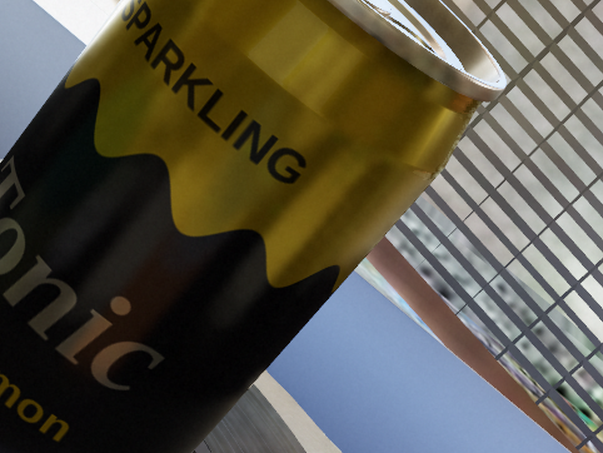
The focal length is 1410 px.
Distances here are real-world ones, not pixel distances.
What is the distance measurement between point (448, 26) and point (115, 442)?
89 millimetres

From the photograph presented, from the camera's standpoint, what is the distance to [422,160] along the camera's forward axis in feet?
0.697

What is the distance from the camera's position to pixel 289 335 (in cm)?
23.0

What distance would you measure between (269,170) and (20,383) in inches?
2.08

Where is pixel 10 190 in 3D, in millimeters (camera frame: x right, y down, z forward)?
(-46, -6, 221)

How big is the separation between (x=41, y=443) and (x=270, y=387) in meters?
0.220

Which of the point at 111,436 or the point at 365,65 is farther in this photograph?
the point at 111,436

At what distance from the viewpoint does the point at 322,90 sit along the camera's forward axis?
0.654ft

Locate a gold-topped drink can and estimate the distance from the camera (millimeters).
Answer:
[292, 35], 198 millimeters

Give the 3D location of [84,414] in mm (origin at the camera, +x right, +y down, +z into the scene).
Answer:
(-34, 29, 220)

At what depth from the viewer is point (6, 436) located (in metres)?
0.221

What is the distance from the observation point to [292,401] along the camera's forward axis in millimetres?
439

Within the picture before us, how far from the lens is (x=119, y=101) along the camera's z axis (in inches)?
8.22

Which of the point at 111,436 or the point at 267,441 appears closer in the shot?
the point at 111,436

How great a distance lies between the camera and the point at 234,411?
301 millimetres

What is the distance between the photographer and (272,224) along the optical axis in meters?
0.208
